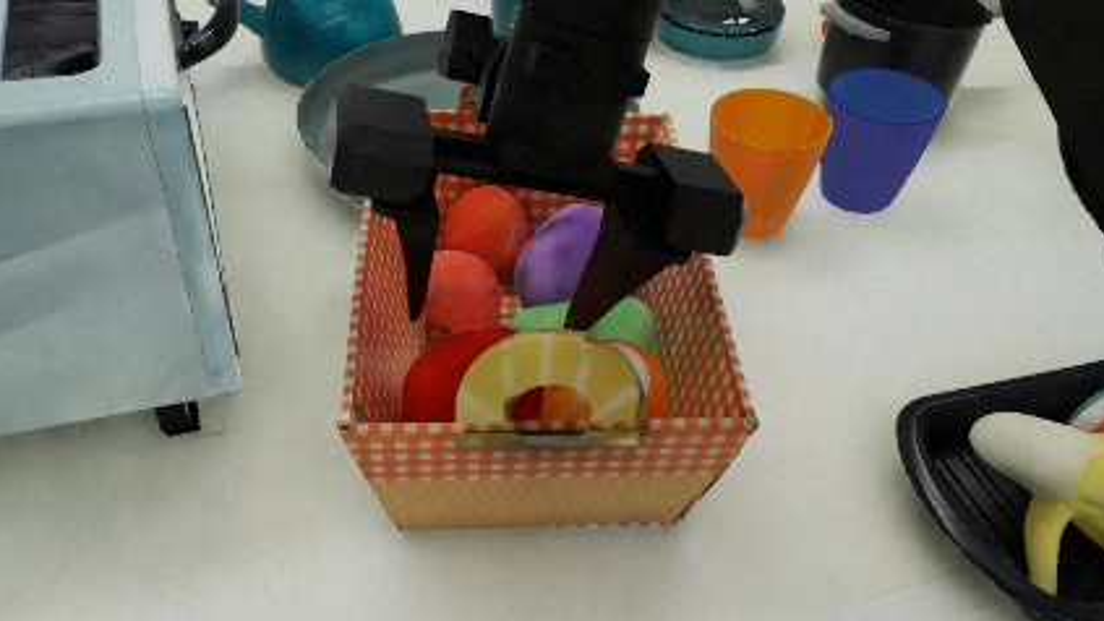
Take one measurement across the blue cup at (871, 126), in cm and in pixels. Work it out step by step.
Physical size ≈ 10.1 cm
Edge pixels: (832, 205), (900, 70)
Apparent size = √((900 − 832)² + (205 − 70)²) = 151 px
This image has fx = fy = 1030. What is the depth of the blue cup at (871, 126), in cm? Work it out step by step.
Depth = focal length × physical size ÷ apparent size = 1030 × 10.1 ÷ 151 = 68.9 cm
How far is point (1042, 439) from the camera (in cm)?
49.0
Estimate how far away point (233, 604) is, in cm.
48.7
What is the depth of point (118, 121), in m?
0.427
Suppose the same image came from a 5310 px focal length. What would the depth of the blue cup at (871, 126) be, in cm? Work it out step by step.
Depth = focal length × physical size ÷ apparent size = 5310 × 10.1 ÷ 151 = 355.2 cm
